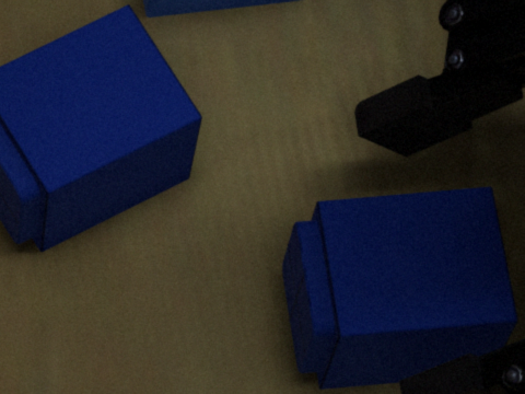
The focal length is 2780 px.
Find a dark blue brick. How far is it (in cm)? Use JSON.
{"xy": [389, 290], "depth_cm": 58.5}
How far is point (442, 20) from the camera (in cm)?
59.4
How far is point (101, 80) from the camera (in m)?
0.60
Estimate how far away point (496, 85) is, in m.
0.59
